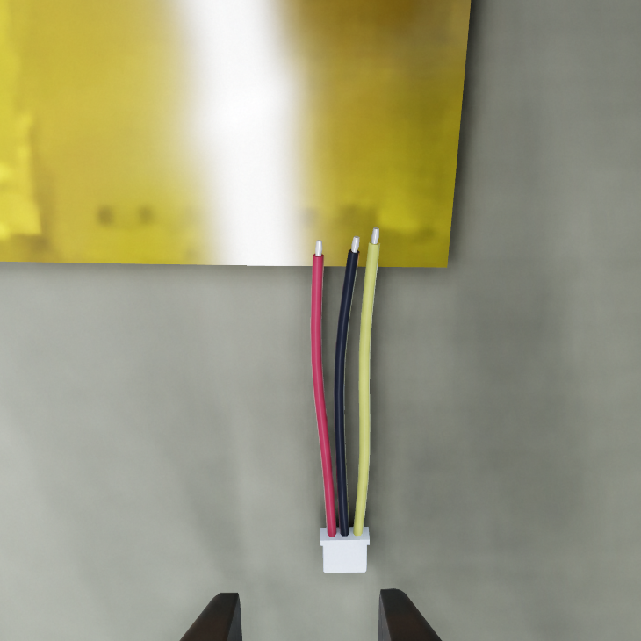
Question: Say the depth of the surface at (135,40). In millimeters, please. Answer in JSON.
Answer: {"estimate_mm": 88}

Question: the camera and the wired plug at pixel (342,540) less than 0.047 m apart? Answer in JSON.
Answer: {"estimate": false}

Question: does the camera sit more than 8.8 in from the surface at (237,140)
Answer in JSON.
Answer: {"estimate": false}

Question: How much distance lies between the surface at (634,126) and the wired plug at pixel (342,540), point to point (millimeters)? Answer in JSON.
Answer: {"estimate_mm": 65}

